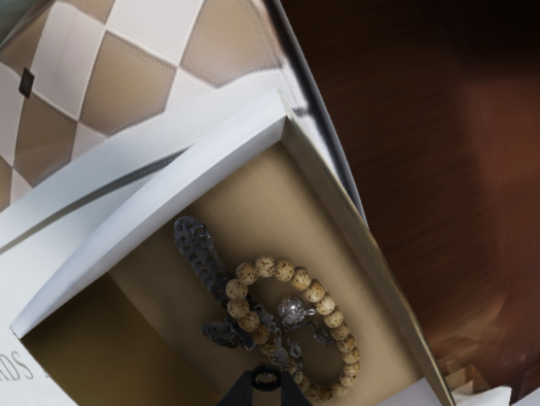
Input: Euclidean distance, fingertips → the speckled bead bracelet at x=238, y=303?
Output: The Euclidean distance from the gripper fingertips to the speckled bead bracelet at x=238, y=303 is 38 mm.
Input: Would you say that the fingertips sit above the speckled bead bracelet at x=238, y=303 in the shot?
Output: No.
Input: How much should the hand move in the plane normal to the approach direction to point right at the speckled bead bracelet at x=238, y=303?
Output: To center the speckled bead bracelet at x=238, y=303 on the tool axis, the gripper moves 13 mm left and 33 mm up.
